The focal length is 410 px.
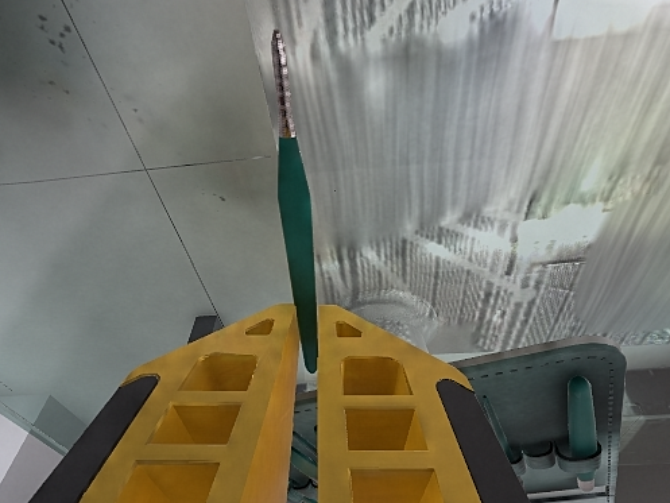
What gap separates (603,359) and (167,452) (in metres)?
0.100

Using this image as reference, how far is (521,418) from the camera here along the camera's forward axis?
0.124m

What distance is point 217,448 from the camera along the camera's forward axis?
0.055 meters

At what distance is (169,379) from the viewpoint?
6.8 cm

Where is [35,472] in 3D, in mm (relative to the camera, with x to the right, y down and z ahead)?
(-715, 529, 975)

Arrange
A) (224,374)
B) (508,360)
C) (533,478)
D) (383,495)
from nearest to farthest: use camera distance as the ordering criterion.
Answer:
(383,495)
(224,374)
(508,360)
(533,478)

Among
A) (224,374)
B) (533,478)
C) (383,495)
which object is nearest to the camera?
(383,495)

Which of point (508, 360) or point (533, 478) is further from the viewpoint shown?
point (533, 478)

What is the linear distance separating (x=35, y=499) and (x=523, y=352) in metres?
0.100

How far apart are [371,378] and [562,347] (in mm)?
54

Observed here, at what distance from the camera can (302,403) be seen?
0.120 m

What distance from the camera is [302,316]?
94 mm

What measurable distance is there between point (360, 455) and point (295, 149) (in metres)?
0.046

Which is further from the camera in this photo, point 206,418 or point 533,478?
point 533,478

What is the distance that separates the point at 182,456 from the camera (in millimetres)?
54

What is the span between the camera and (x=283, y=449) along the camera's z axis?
81mm

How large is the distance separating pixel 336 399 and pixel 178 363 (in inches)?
1.16

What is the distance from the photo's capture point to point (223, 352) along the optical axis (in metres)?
0.075

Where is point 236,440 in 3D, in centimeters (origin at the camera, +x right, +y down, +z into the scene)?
(-1.4, 2.6, 5.7)

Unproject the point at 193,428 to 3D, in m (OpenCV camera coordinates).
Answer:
(-0.024, 0.030, 0.069)

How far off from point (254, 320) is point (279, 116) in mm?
44

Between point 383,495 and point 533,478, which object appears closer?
point 383,495

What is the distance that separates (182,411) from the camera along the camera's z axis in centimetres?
6.5
